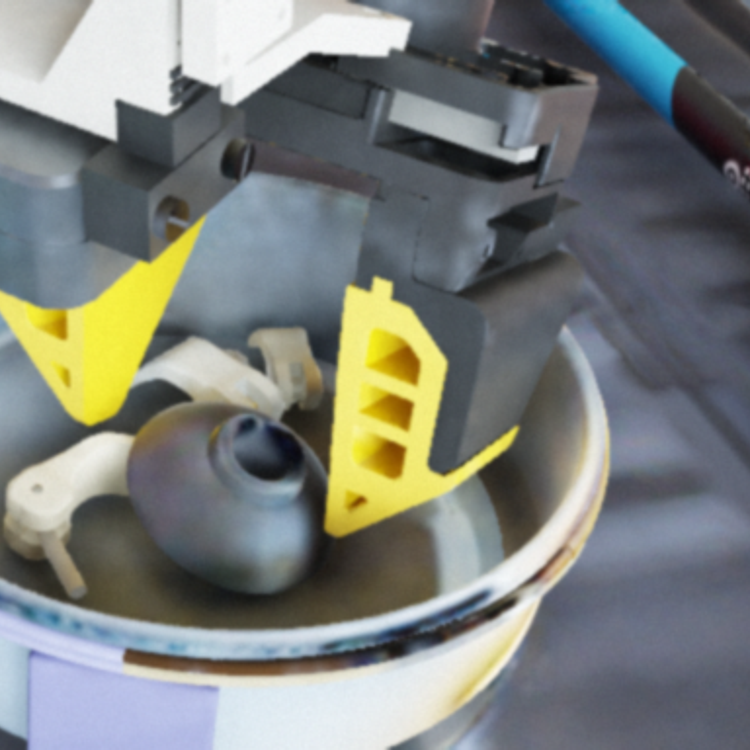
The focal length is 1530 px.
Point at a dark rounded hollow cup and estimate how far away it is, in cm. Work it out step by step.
Location: (211, 452)
Endpoints: (154, 417), (313, 576)
Size in the image = sqrt((313 - 154)^2 + (576 - 417)^2) = 225 px
Physical size ≈ 4.6 cm
Depth = focal length * physical size / size in the image = 1530 * 4.6 / 225 = 31.3 cm
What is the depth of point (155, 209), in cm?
20.6
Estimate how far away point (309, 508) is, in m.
0.31
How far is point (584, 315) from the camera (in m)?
0.41
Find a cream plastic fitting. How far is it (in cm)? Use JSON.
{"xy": [284, 354], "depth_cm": 35.8}
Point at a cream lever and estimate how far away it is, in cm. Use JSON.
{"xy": [38, 493], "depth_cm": 30.5}
